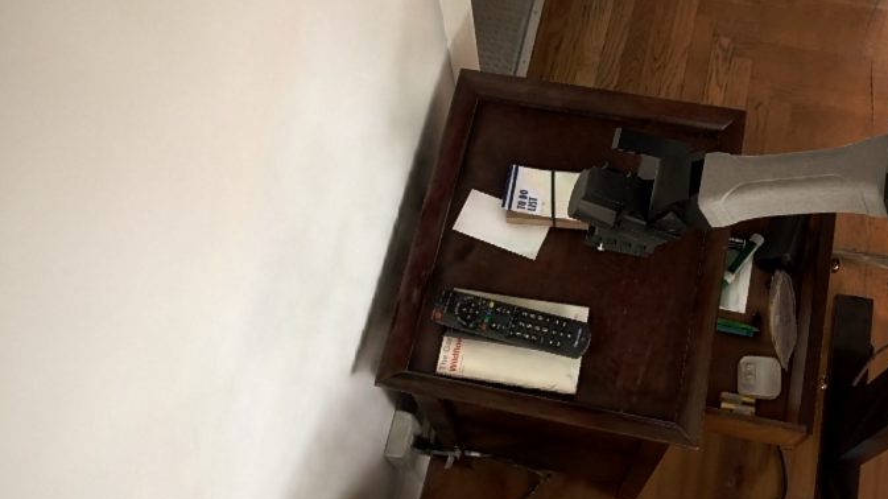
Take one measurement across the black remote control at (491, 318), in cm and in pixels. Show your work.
Actual size ≈ 21.1 cm
Endpoints: (435, 304), (589, 343)
Size in pixels = √((589 − 435)² + (343 − 304)²) = 159 px
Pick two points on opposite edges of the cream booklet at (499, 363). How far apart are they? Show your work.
Actual size ≈ 18.8 cm
Endpoints: (439, 354), (577, 375)
Size in pixels = √((577 − 439)² + (375 − 354)²) = 140 px
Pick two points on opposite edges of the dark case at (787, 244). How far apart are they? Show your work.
Actual size ≈ 6.2 cm
Endpoints: (763, 240), (805, 247)
Size in pixels = √((805 − 763)² + (247 − 240)²) = 43 px
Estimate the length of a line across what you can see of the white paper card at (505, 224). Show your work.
Actual size ≈ 12.8 cm
Endpoints: (462, 208), (543, 239)
Size in pixels = √((543 − 462)² + (239 − 208)²) = 87 px
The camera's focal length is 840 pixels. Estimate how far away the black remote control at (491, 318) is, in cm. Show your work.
Distance = focal length × actual size ÷ size in pixels = 840 × 21.1 ÷ 159 = 111.5 cm
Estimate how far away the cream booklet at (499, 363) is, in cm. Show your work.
Distance = focal length × actual size ÷ size in pixels = 840 × 18.8 ÷ 140 = 112.8 cm
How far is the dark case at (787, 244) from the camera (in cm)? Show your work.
Distance = focal length × actual size ÷ size in pixels = 840 × 6.2 ÷ 43 = 121.1 cm
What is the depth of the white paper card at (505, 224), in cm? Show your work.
Distance = focal length × actual size ÷ size in pixels = 840 × 12.8 ÷ 87 = 123.6 cm
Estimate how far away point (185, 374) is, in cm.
68.4
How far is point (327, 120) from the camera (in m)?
0.879
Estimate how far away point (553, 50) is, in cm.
209.4
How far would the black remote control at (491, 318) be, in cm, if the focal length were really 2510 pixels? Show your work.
Distance = focal length × actual size ÷ size in pixels = 2510 × 21.1 ÷ 159 = 333.1 cm
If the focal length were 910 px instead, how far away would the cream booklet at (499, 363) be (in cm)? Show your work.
Distance = focal length × actual size ÷ size in pixels = 910 × 18.8 ÷ 140 = 122.2 cm
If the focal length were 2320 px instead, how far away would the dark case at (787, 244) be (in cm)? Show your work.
Distance = focal length × actual size ÷ size in pixels = 2320 × 6.2 ÷ 43 = 334.5 cm
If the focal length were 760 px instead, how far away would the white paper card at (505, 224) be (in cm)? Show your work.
Distance = focal length × actual size ÷ size in pixels = 760 × 12.8 ÷ 87 = 111.8 cm
